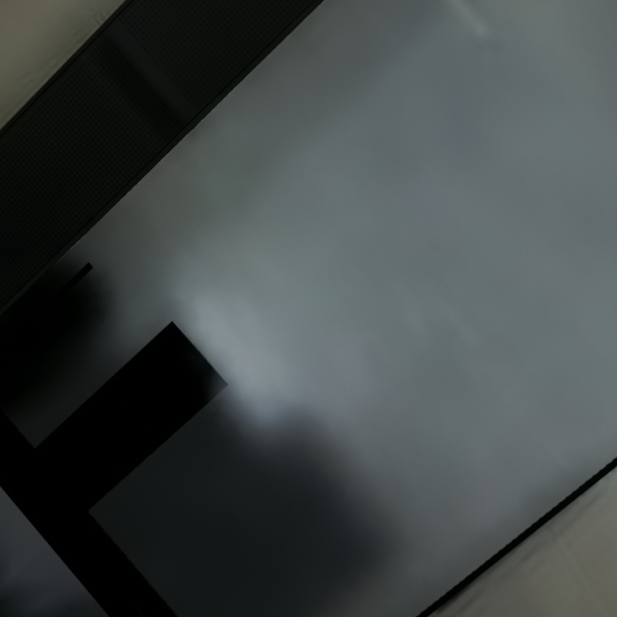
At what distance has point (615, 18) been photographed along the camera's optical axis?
221.0 centimetres

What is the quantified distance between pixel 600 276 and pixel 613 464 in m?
0.411

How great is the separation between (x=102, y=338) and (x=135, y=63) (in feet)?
2.105

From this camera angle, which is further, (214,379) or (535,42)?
(214,379)

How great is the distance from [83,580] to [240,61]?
1.248 meters

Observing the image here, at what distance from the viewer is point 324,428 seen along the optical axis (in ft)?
7.978

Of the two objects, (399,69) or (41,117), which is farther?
(41,117)

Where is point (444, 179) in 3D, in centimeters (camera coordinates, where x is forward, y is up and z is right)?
(232.0, 28.3, 29.7)

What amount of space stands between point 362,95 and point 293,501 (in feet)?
3.075

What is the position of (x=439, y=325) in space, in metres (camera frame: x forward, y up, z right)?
(2.351, -0.037, 0.291)

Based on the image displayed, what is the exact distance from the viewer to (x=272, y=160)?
2.402 meters

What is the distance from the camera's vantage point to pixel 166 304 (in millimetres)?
2490

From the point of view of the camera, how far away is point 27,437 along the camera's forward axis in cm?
260.0

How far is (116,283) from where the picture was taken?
2.512 meters

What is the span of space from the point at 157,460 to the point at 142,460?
37 millimetres

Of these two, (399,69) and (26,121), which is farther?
(26,121)

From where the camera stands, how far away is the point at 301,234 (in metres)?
2.403

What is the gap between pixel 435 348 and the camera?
2.358 m

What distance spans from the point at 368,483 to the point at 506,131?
2.768ft

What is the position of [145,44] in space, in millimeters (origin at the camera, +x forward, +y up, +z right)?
(2439, 599, -369)

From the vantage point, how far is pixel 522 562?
2357mm
